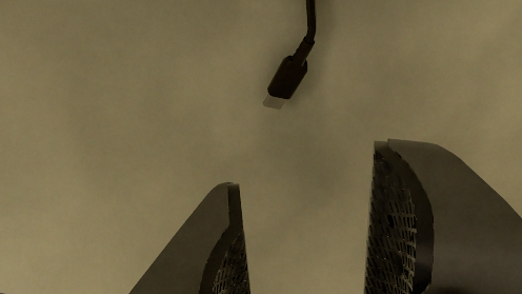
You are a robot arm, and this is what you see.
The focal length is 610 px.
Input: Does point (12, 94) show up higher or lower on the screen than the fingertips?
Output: higher
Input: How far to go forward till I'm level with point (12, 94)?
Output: 0.084 m
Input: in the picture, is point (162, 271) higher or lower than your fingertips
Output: lower
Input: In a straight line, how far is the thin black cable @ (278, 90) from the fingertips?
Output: 0.083 m
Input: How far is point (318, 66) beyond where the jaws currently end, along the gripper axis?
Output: 0.084 m
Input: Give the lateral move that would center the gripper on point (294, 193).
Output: 0.001 m left
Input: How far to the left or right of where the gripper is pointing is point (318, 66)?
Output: 0.007 m right
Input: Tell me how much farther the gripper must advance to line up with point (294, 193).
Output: 0.096 m
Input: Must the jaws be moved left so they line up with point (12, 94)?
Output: yes
